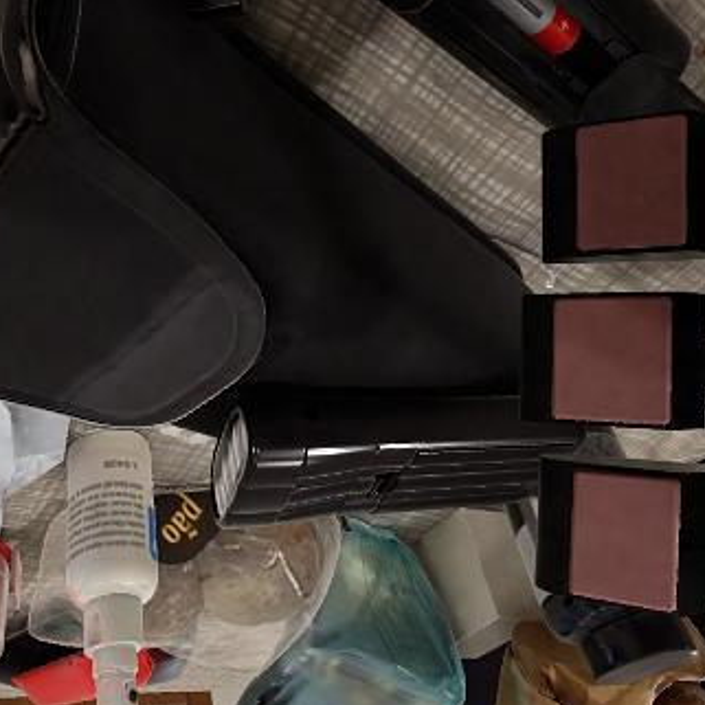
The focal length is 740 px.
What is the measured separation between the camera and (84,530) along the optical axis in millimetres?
287

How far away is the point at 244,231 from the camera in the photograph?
158 mm

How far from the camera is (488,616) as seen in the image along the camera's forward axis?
1.404 ft

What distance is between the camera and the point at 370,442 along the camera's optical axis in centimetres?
19.6

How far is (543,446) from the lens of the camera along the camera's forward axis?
21.9cm

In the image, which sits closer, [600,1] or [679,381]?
[679,381]

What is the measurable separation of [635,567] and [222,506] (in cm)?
11.0

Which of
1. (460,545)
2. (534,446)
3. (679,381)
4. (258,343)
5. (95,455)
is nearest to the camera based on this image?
(679,381)

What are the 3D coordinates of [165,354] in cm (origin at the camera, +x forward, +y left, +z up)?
(16.7, 4.3, -0.1)

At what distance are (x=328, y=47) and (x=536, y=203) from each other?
0.102m

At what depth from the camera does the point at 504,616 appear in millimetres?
425

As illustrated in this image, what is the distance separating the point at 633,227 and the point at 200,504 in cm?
27.1

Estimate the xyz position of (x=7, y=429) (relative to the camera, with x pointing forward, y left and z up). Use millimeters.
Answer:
(276, 133, -30)

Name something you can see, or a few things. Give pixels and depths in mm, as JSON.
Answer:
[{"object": "black case", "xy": [203, 176], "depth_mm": 149}, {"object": "plastic mailer bag", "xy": [16, 451], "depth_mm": 300}, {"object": "white spray bottle", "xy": [102, 530], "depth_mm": 286}, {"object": "black flashlight", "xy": [266, 460], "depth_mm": 184}]

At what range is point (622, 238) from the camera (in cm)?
14.3

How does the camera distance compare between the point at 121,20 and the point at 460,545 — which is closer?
the point at 121,20

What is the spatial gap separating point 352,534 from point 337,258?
0.282 metres

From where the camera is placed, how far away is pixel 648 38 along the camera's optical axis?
0.665 feet
